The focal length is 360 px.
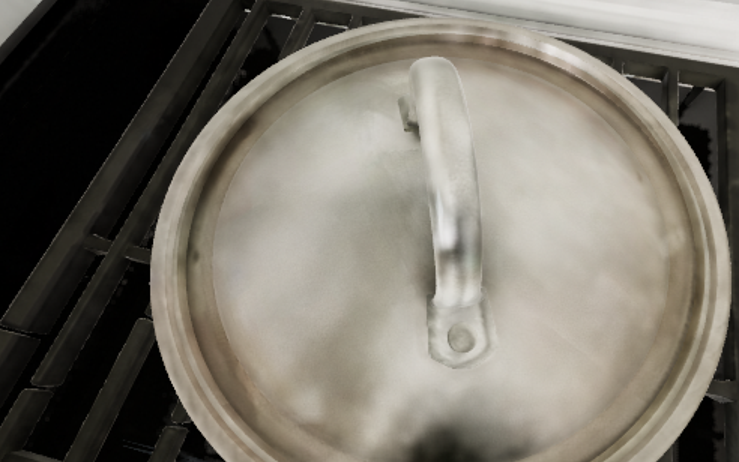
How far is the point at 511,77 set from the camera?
5.89 inches

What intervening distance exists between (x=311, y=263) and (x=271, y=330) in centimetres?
2.4

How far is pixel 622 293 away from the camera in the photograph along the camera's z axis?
0.326ft

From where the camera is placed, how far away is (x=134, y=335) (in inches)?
10.94

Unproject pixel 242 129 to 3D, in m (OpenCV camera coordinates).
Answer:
(-0.046, -0.038, 0.164)

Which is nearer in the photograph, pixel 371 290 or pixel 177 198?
pixel 371 290

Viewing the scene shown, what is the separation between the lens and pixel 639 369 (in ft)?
0.30

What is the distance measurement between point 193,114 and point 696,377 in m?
0.39

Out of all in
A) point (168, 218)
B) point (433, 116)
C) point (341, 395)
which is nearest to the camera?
point (433, 116)

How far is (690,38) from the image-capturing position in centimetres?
35.6

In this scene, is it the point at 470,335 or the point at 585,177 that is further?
the point at 585,177

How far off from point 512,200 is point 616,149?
54mm

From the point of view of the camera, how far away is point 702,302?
0.309 ft

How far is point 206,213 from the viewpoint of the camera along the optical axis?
0.486 feet

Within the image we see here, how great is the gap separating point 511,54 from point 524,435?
15.3 centimetres

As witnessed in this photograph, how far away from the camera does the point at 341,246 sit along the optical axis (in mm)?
118

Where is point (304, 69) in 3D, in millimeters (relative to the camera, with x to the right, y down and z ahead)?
(-23, -65, 170)
